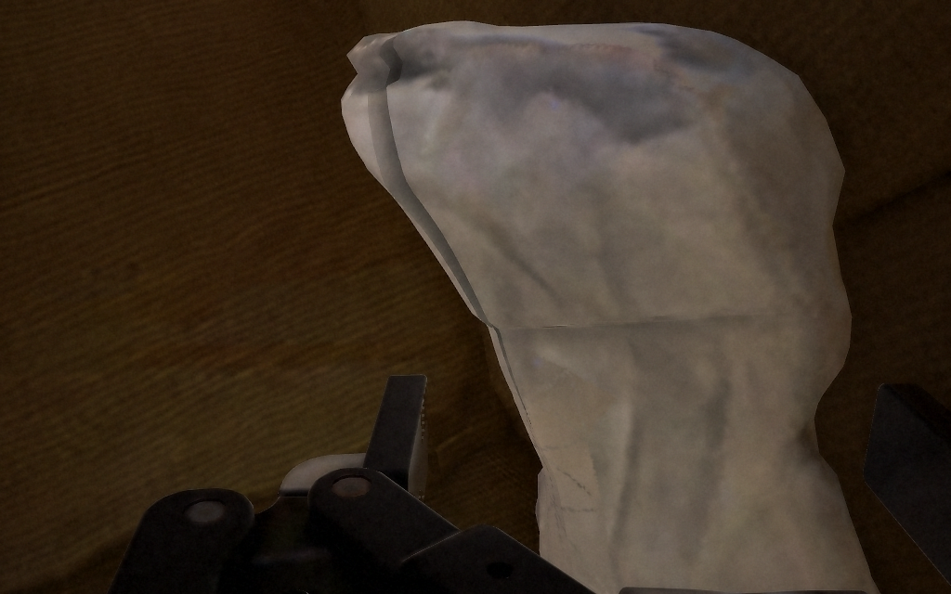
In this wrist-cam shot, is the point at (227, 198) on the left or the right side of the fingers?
left
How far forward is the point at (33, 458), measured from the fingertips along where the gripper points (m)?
0.089 metres
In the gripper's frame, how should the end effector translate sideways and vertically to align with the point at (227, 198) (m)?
left 0.128 metres, up 0.011 metres
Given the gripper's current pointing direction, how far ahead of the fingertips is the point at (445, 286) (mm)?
160 millimetres
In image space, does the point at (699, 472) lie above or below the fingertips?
below
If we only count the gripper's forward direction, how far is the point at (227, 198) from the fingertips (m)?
0.146 metres
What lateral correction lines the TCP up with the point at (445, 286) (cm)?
left 4.7 centimetres
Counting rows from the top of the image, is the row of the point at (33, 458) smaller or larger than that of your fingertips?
larger
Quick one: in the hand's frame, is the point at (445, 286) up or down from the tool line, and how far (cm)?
down 2.8 centimetres
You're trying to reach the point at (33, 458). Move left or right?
left
